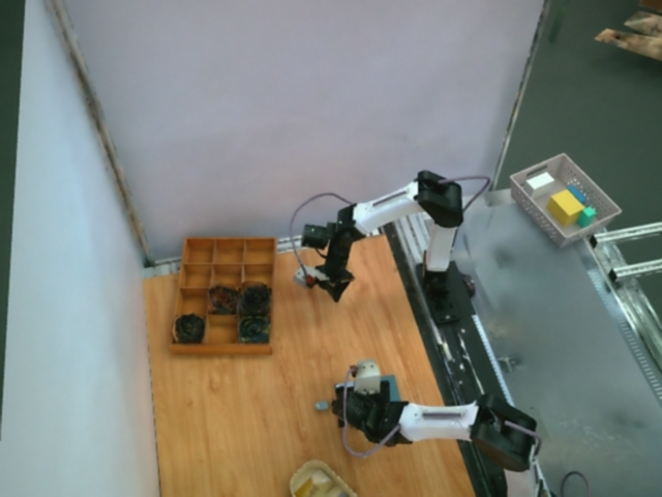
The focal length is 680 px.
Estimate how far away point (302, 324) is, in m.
1.822
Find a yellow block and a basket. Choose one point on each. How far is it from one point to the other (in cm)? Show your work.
Yellow block: pixel (565, 203), depth ≈ 200.2 cm
Basket: pixel (542, 222), depth ≈ 198.4 cm
Difference across the image ≈ 9.1 cm
Depth difference = 200.2 - 198.4 = 1.8 cm
Distance = sqrt(difference across the image^2 + depth difference^2) = sqrt(9.1^2 + 1.8^2) = 9.3 cm
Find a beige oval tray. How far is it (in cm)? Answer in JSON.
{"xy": [340, 487], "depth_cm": 156.6}
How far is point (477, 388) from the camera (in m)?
1.718
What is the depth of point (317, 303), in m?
1.861
